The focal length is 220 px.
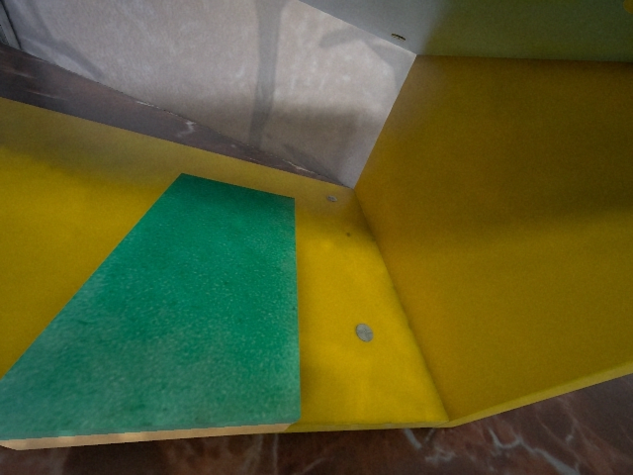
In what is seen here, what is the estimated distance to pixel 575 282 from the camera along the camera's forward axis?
6.3 centimetres

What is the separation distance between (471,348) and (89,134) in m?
0.277

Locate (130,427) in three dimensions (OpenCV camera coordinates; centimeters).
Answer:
(-4.2, 4.3, 4.9)

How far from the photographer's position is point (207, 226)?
102mm

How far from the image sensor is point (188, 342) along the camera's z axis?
0.211 feet

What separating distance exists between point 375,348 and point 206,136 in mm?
282

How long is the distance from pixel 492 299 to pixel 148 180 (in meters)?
0.201

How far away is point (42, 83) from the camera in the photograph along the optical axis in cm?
23.3

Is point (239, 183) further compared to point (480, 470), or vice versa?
point (239, 183)

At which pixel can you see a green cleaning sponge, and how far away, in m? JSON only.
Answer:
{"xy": [206, 297], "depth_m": 0.076}

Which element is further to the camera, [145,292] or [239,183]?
[239,183]

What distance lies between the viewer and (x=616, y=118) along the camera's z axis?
2.41 inches

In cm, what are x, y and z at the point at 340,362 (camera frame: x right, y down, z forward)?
(1.1, 5.5, 9.5)

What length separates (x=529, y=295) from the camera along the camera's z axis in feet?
0.238

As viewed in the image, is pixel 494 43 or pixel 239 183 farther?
pixel 239 183

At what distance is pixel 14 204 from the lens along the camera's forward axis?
0.104 meters

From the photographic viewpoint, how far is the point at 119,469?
65 mm

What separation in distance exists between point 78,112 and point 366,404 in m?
0.337
